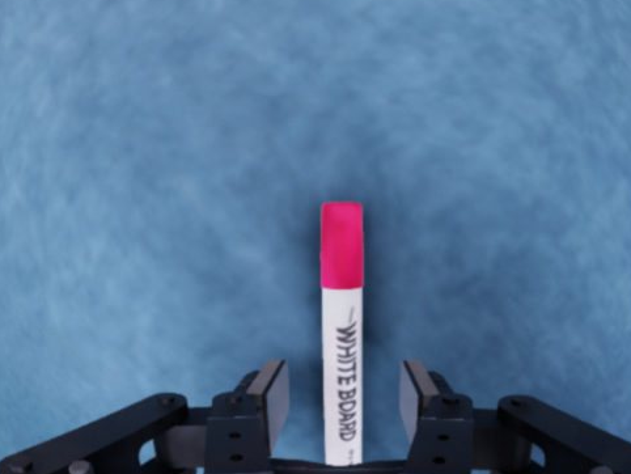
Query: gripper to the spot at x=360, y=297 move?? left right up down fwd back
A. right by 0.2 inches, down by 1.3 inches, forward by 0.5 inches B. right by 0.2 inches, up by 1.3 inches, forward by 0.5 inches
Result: B. right by 0.2 inches, up by 1.3 inches, forward by 0.5 inches
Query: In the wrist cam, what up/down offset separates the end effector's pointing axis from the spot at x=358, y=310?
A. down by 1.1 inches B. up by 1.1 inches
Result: B. up by 1.1 inches
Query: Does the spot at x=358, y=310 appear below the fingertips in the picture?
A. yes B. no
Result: B. no
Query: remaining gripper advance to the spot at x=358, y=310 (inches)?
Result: 0.5 inches
